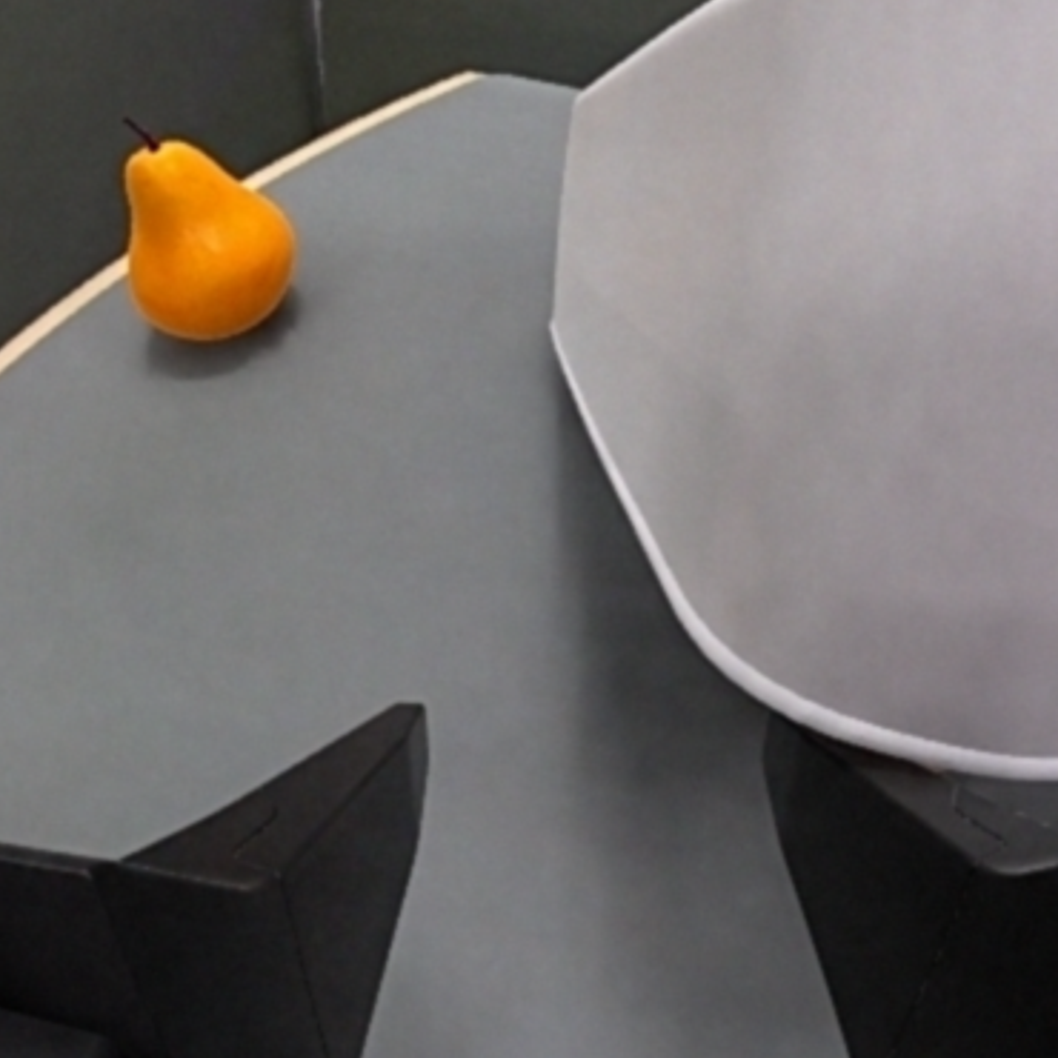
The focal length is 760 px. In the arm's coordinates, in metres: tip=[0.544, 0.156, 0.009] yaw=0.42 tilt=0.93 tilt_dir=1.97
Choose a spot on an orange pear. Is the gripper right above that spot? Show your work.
Orange pear: pixel (201, 255)
Going straight down, the gripper lands at: (560, 876)
Gap right in the image ≈ -0.137 m
Gap up in the image ≈ 0.208 m
Image right, in the arm's axes = (cos(yaw), sin(yaw)) = (cos(0.42), sin(0.42)) = (0.913, 0.408)
Image up, in the arm's axes = (-sin(yaw), cos(yaw)) = (-0.408, 0.913)
Move = gap right × image right + gap up × image up = -0.137 × (0.913, 0.408) + 0.208 × (-0.408, 0.913) = (-0.210, 0.134) m
Target = tip + move = (0.544, 0.156) + (-0.210, 0.134) = (0.334, 0.290) m
Length of the move = √((-0.210)² + 0.134²) = 0.249 m
Lined up (within 0.02 m)? 0.249 ≥ 0.02, so no
